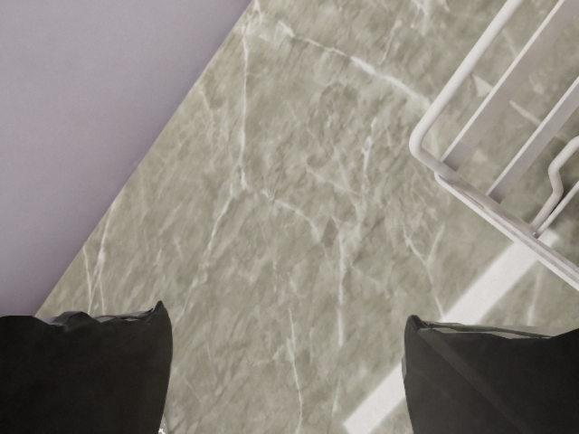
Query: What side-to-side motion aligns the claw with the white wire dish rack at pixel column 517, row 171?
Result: Right 120 mm
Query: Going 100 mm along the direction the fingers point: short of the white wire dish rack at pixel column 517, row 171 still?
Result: Yes
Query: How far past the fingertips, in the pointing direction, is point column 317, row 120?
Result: About 382 mm
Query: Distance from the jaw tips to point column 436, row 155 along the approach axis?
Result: About 290 mm
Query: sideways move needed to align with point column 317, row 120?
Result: Right 24 mm
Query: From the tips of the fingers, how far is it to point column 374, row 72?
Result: About 395 mm
